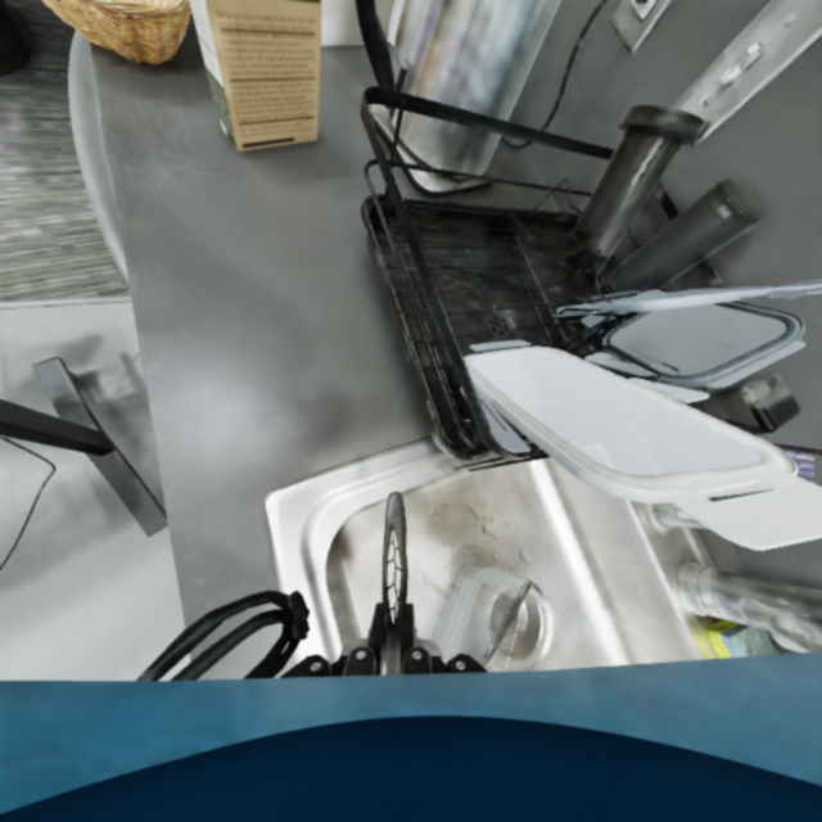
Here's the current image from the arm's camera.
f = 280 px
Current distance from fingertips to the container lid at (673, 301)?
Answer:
29.3 cm
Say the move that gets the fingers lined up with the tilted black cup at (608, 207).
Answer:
Right by 23.2 cm, up by 36.4 cm
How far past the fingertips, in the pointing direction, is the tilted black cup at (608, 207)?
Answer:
12.0 cm
